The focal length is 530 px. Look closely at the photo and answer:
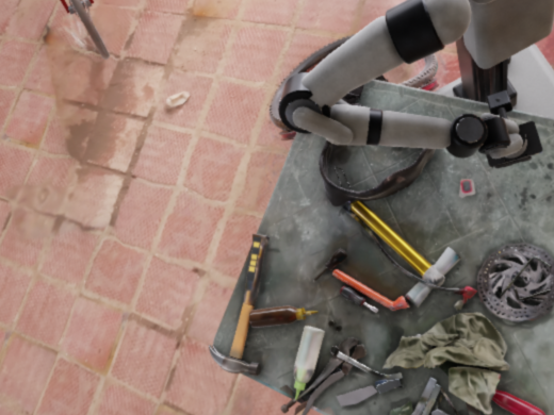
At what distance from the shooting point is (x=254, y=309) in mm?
1283

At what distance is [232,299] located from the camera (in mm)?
1308

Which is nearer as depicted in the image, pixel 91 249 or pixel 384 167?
pixel 384 167

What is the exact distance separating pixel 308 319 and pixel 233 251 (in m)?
0.94

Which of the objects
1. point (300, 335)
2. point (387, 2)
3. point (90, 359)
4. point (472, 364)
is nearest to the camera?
point (472, 364)

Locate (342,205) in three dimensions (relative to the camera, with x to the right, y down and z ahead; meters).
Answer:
(0.158, -0.004, 1.267)

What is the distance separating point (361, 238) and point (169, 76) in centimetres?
158.2

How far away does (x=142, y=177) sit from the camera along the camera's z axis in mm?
2405

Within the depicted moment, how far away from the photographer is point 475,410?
1011 mm

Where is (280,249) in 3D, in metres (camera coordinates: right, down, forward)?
(0.010, 0.102, 1.295)

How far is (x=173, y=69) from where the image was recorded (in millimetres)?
2488

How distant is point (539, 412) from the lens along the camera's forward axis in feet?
3.19

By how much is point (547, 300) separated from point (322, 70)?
2.134 ft

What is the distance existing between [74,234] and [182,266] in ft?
1.97

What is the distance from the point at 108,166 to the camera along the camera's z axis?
8.190 ft

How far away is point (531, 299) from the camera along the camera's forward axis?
1049 millimetres

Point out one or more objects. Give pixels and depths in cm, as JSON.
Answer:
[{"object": "gold bike pump", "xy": [402, 247], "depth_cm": 115.5}, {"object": "brake disc", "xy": [509, 271], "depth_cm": 107.5}, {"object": "pliers", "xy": [308, 403], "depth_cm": 116.4}, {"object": "orange tube", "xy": [359, 286], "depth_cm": 118.8}, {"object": "green rag", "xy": [461, 358], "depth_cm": 101.5}, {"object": "white squeeze bottle", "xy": [313, 342], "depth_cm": 117.1}]

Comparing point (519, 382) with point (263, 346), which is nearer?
point (519, 382)
